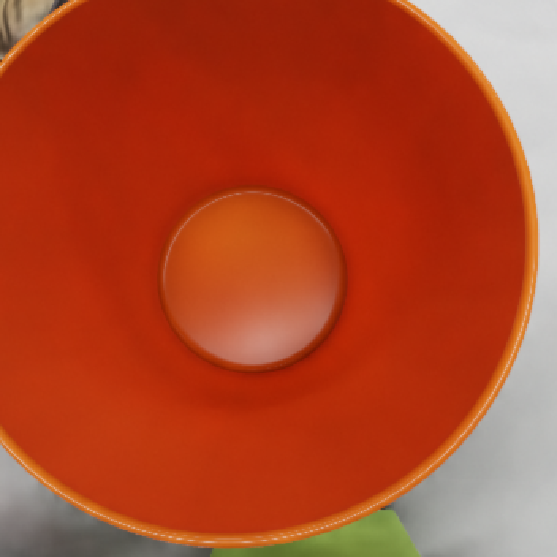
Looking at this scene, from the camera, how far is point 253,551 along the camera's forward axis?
9.9 centimetres

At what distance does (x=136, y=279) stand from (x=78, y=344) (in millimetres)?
39

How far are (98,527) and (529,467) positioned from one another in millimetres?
147

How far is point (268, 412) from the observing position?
8.9 centimetres

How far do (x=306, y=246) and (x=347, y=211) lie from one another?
0.068ft

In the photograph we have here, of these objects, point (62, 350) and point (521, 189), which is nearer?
point (521, 189)

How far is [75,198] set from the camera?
0.08 metres

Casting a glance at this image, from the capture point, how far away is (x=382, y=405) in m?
0.07

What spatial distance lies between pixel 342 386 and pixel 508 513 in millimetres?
96

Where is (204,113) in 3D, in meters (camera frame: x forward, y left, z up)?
(0.090, 0.015, 0.035)

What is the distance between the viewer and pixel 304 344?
12.5cm

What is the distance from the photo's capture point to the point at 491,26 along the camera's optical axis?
0.14m

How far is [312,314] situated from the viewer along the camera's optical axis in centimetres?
12.6

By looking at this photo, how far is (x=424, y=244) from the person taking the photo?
76mm

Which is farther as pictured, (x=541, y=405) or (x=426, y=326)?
(x=541, y=405)

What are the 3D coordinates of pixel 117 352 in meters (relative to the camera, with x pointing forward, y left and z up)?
(0.087, 0.033, -0.015)
